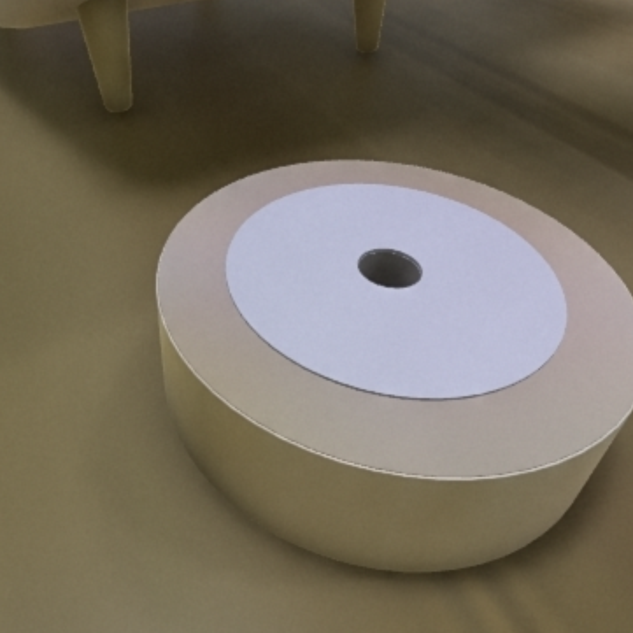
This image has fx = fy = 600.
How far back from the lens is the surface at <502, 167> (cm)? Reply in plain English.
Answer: The surface at <502, 167> sits about 18.4 cm away.
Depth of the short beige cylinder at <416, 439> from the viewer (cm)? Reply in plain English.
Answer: It's roughly 7.8 cm from the lens.
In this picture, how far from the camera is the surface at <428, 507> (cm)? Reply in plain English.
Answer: It's roughly 7.9 cm from the lens.
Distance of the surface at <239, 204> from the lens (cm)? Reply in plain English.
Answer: It's roughly 11.4 cm from the lens.
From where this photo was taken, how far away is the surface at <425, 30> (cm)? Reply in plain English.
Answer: Roughly 28.4 cm.
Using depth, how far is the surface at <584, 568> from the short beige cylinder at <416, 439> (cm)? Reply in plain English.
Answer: That's roughly 3.7 cm.
